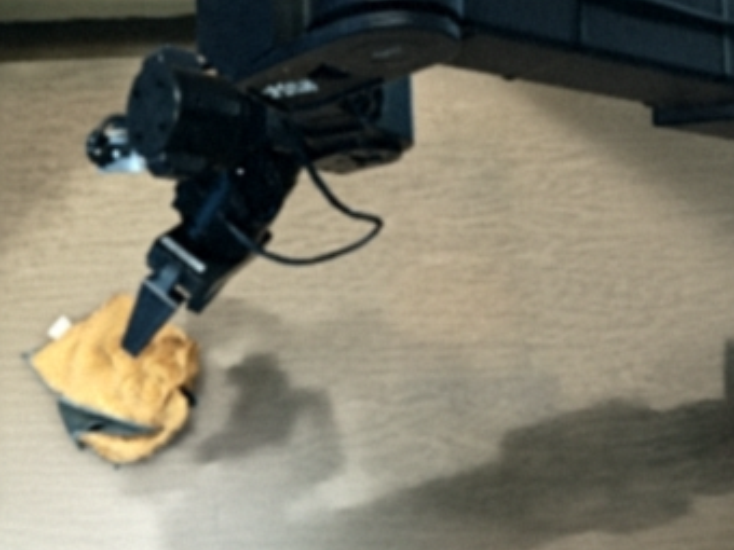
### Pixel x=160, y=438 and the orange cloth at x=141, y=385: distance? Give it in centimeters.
4.9

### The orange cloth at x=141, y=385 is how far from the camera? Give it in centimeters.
90.3

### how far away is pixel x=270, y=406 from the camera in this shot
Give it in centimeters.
95.9

